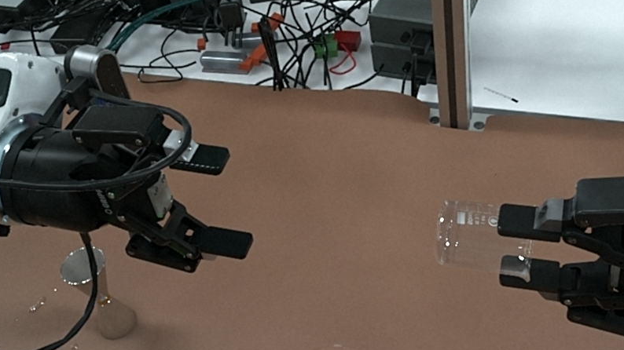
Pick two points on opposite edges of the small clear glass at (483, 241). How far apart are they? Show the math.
Actual span ≈ 4.3 cm
Edge pixels: (478, 270), (491, 204)
Span in pixels = √((491 - 478)² + (270 - 204)²) = 67 px
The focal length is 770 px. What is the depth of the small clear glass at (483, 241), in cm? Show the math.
Distance from the camera = focal length · actual span / span in pixels = 770 · 4.3 / 67 = 49.4 cm
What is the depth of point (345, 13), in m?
1.248
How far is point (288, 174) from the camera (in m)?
1.037
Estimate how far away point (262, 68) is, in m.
1.221
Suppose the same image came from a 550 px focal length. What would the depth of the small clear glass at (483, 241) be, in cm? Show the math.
Distance from the camera = focal length · actual span / span in pixels = 550 · 4.3 / 67 = 35.3 cm
